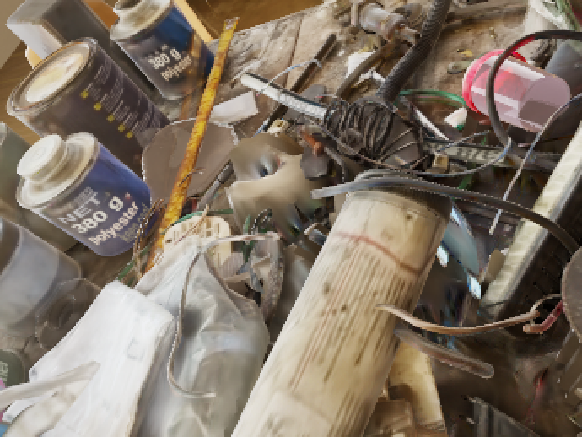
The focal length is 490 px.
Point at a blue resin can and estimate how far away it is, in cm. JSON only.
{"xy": [167, 48], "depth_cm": 57.0}
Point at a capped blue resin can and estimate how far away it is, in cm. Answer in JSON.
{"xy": [91, 193], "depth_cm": 43.3}
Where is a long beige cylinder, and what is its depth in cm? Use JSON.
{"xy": [316, 388], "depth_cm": 21.7}
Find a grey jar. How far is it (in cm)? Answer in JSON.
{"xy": [39, 274], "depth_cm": 44.2}
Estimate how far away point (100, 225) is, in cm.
45.2
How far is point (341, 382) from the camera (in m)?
0.22
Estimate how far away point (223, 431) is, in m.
0.25
